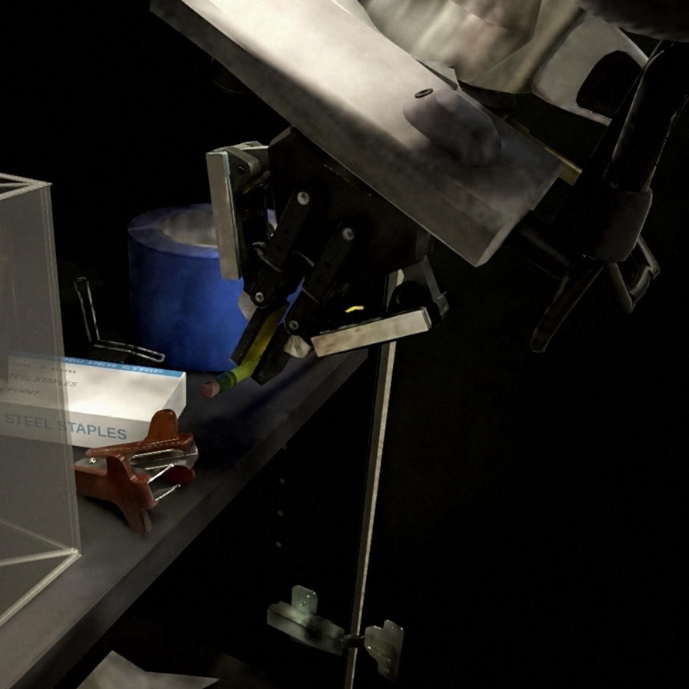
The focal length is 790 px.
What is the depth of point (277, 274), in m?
0.36
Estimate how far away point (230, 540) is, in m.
0.68
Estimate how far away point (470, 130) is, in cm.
21.7
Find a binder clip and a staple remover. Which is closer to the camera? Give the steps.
Binder clip: pixel (111, 352), depth ~ 46.2 cm
Staple remover: pixel (104, 472), depth ~ 34.4 cm
Compare the depths: 34.4 < 46.2
Closer to the camera: staple remover
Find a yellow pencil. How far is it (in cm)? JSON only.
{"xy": [206, 390], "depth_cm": 36.7}
